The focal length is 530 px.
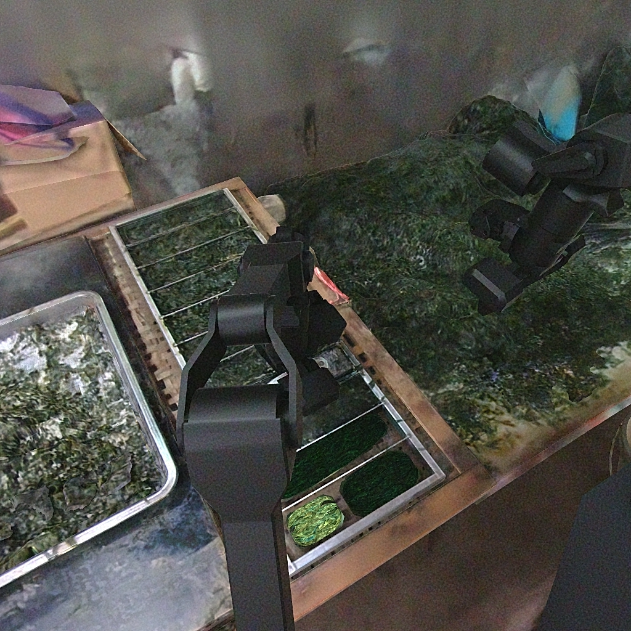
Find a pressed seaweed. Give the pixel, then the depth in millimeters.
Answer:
(137, 235), 1010 millimeters

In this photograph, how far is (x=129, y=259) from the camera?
3.131ft

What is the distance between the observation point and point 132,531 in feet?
2.183

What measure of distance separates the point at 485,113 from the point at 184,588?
1448 millimetres

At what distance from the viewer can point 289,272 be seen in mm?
539

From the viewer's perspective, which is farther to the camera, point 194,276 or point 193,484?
point 194,276

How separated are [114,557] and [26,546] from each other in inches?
3.91

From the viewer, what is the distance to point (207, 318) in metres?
0.888

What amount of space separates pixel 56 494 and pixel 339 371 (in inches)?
16.30

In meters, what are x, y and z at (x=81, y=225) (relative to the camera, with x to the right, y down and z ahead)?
(-0.456, -0.175, 1.038)

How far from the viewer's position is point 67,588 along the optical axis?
2.050ft

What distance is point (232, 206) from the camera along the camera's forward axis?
105.1cm

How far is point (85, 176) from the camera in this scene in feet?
3.275

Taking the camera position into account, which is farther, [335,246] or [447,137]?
[447,137]

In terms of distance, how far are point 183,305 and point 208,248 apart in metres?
0.138

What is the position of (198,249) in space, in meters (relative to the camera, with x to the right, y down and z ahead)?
(-0.216, -0.121, 0.982)

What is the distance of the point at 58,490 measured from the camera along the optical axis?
0.668 m

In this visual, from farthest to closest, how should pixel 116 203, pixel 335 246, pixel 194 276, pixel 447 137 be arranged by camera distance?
1. pixel 447 137
2. pixel 335 246
3. pixel 116 203
4. pixel 194 276
